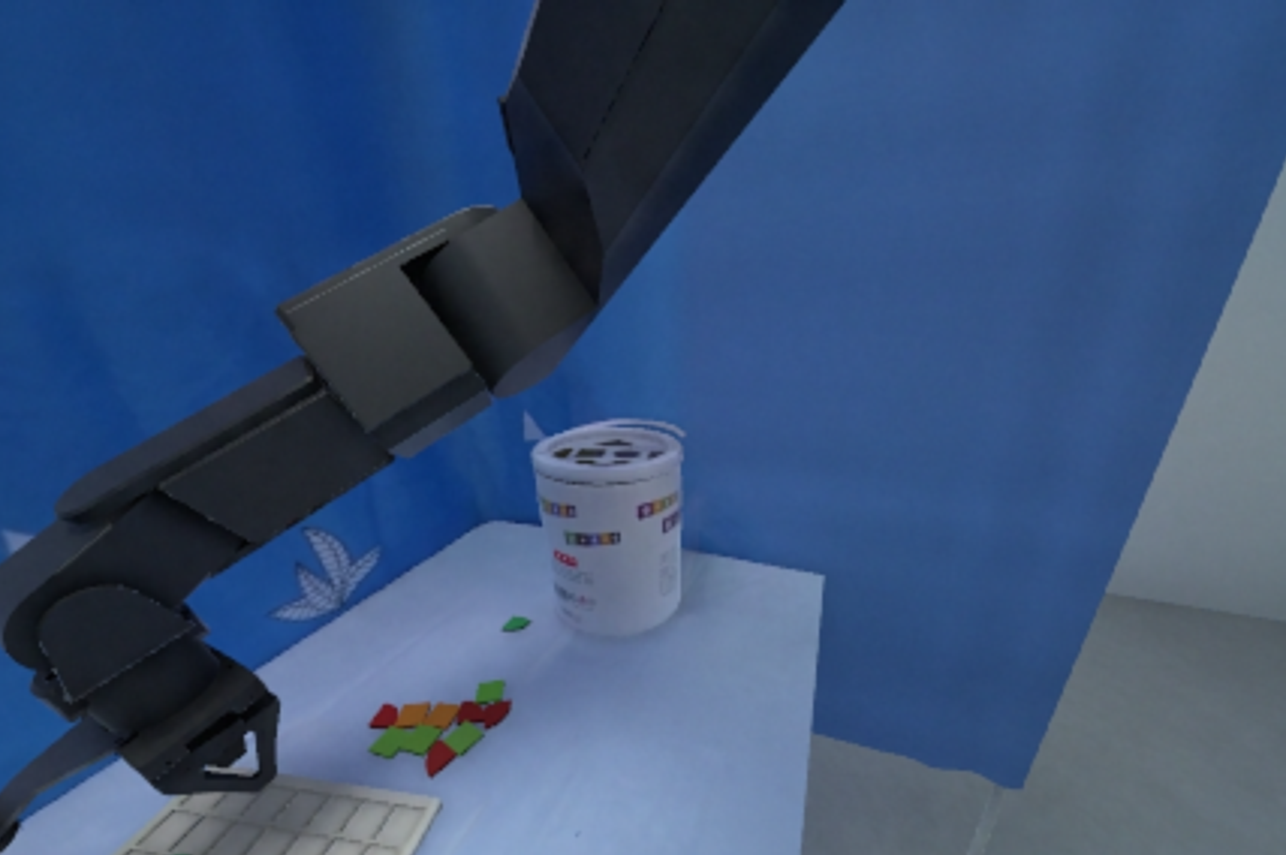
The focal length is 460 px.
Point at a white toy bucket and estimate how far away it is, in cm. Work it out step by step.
Location: (639, 591)
Edge pixels: (548, 551), (680, 548)
Apparent size = √((680 - 548)² + (551 - 548)²) = 132 px
Physical size ≈ 15.7 cm
Distance from the camera = focal length · physical size / apparent size = 460 · 15.7 / 132 = 54.7 cm
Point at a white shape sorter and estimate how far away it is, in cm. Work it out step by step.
Location: (549, 465)
Edge pixels: (533, 459), (680, 444)
Apparent size = √((680 - 533)² + (459 - 444)²) = 148 px
Physical size ≈ 17.5 cm
Distance from the camera = focal length · physical size / apparent size = 460 · 17.5 / 148 = 54.4 cm
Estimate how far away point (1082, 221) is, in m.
0.461
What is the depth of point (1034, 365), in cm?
51.4
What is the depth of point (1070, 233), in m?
0.466
